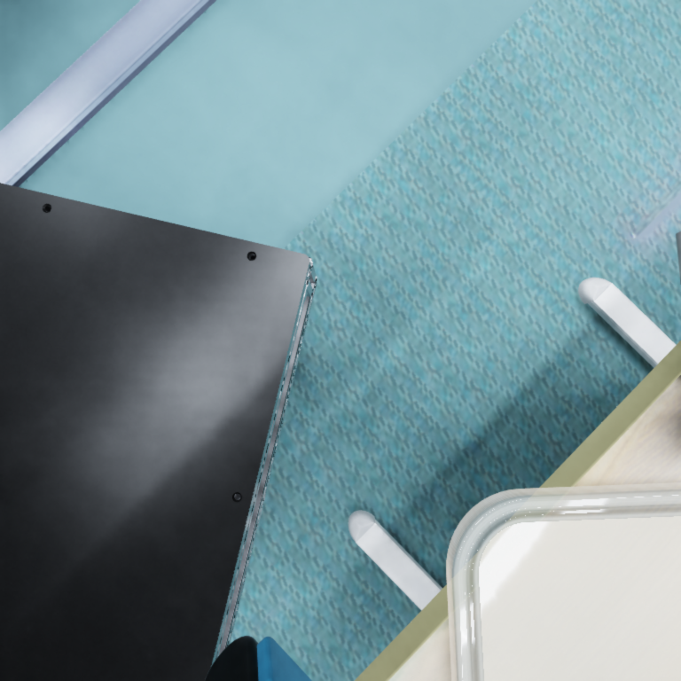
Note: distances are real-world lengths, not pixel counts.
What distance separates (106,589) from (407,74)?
0.941m

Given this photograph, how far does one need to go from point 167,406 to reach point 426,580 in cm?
57.6

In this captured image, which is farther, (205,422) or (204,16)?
(204,16)

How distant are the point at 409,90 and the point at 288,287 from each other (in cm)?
61.1

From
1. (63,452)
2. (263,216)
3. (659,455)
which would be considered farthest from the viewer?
(263,216)

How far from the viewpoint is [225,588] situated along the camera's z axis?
44.4 cm

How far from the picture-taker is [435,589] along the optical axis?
773 mm

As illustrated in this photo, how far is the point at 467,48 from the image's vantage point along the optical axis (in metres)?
0.862

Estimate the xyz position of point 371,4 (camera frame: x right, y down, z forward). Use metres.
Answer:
(0.060, -0.654, 0.867)

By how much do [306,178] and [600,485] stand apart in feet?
2.568

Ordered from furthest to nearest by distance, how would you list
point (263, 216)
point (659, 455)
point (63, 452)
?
point (263, 216) → point (63, 452) → point (659, 455)

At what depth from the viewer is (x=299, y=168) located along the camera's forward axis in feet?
2.785

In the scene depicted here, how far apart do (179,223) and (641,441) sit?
0.832m

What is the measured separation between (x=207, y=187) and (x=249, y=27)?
0.326 meters

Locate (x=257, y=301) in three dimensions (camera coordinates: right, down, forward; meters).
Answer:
(-0.086, -0.041, 0.460)

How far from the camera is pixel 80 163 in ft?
2.788

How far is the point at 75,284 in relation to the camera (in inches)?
18.16

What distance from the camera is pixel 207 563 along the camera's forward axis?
0.446 m

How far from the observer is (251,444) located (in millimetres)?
452

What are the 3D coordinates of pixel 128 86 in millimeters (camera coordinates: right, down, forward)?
(-410, -490, 858)

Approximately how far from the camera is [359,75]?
859 mm

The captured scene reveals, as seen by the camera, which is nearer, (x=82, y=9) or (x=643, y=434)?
(x=643, y=434)

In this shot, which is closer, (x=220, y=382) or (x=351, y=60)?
(x=220, y=382)
